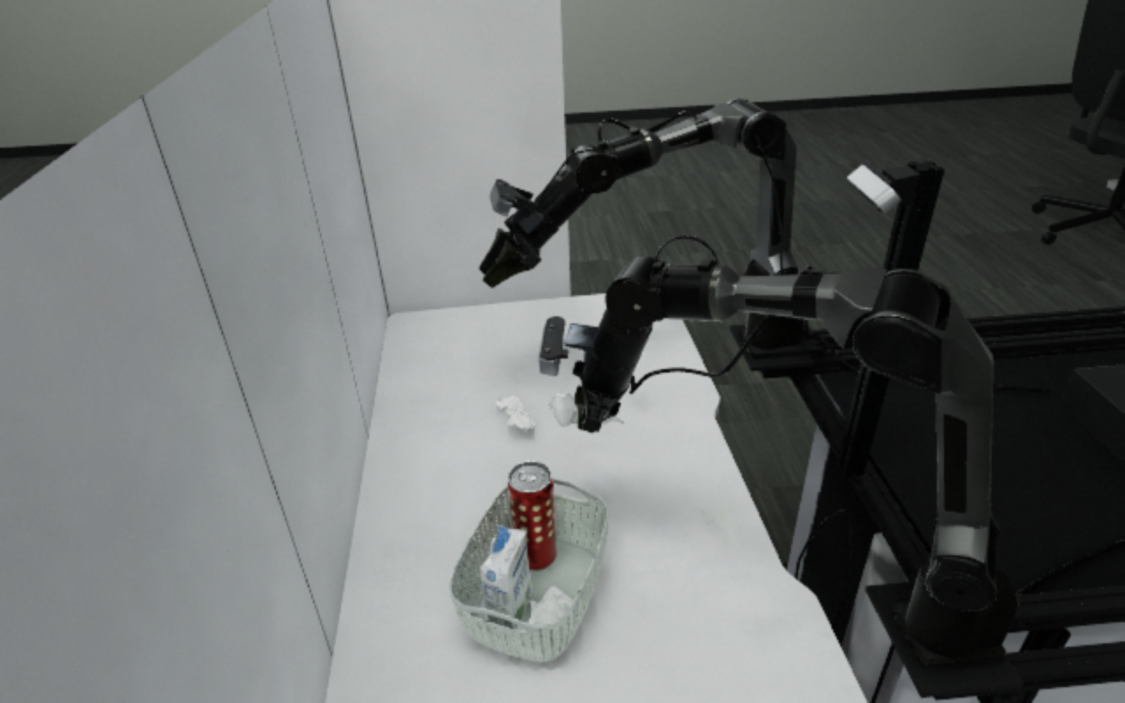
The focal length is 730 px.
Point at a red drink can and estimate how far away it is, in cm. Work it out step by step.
Pixel: (522, 498)
Endpoints: (511, 517), (555, 514)
Size in the image = sqrt((555 - 511)^2 + (517 - 514)^2) = 44 px
True size: about 5.4 cm
Depth = focal length * true size / size in the image = 730 * 5.4 / 44 = 89.6 cm
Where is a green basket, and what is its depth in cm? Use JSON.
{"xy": [568, 568], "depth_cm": 96.5}
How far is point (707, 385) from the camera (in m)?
1.29
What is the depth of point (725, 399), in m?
2.46
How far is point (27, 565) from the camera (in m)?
0.36
